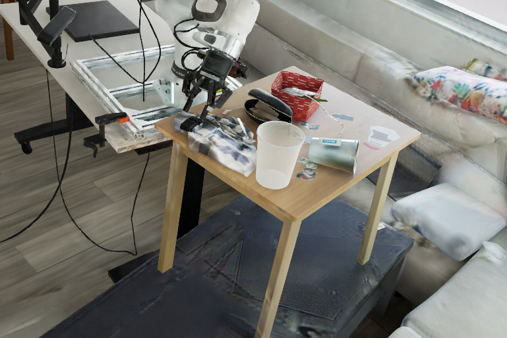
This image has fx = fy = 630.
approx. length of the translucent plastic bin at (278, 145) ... 0.17 meters.
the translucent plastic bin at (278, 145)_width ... 0.10 meters.
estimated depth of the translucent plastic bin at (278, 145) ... 1.58 meters.
